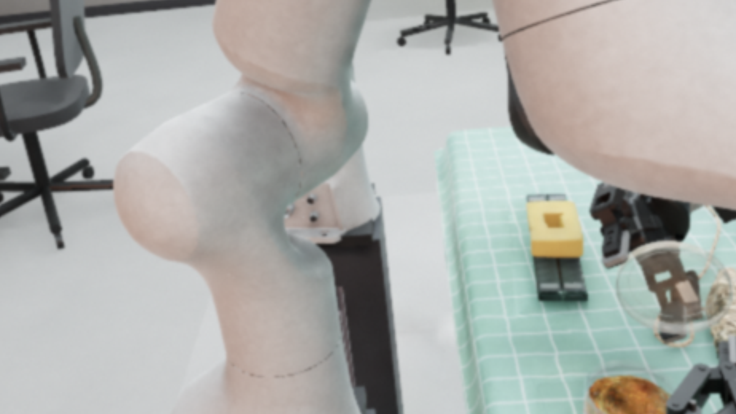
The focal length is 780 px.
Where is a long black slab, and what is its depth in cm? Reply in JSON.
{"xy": [566, 274], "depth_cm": 101.5}
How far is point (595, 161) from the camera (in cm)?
34.1
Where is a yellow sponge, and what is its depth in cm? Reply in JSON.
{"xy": [550, 217], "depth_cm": 110.9}
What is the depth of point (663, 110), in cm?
31.7
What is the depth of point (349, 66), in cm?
59.7
